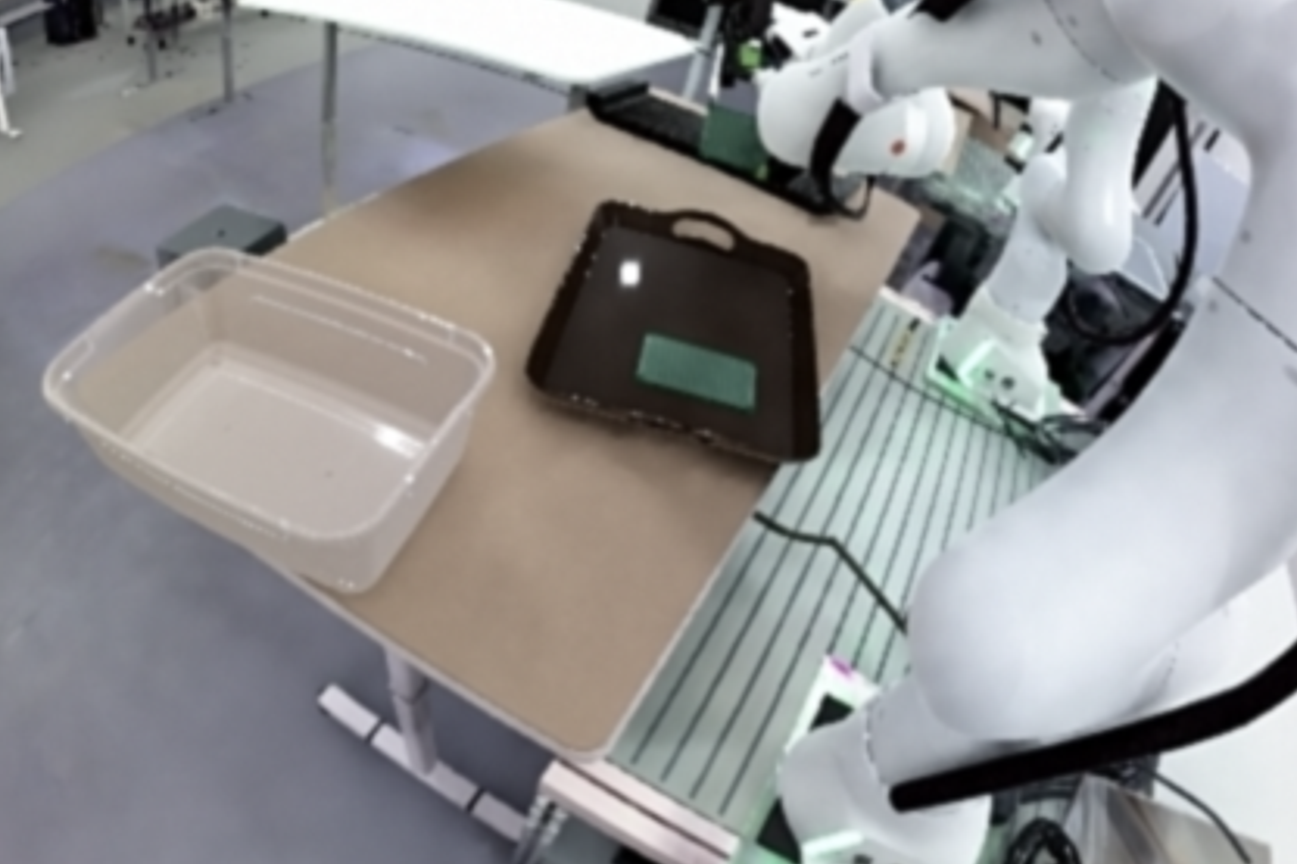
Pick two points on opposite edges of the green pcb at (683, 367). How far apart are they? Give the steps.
Actual size ≈ 11.9 cm
Opposite edges: (642, 356), (754, 388)
Apparent size = sqrt((754 - 642)^2 + (388 - 356)^2) = 116 px
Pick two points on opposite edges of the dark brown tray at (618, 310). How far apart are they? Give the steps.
Actual size ≈ 28.7 cm
Opposite edges: (558, 287), (816, 357)
Apparent size = sqrt((816 - 558)^2 + (357 - 287)^2) = 267 px
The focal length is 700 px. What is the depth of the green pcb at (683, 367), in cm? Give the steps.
Distance = focal length * actual size / apparent size = 700 * 11.9 / 116 = 71.8 cm
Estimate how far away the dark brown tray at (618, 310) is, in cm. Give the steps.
Distance = focal length * actual size / apparent size = 700 * 28.7 / 267 = 75.2 cm
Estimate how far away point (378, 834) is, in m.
1.185
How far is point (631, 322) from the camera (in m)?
0.719
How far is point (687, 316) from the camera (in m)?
0.749
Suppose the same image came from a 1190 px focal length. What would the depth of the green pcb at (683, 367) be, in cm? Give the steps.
Distance = focal length * actual size / apparent size = 1190 * 11.9 / 116 = 122.1 cm
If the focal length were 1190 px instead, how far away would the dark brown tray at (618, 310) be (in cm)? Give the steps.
Distance = focal length * actual size / apparent size = 1190 * 28.7 / 267 = 127.9 cm
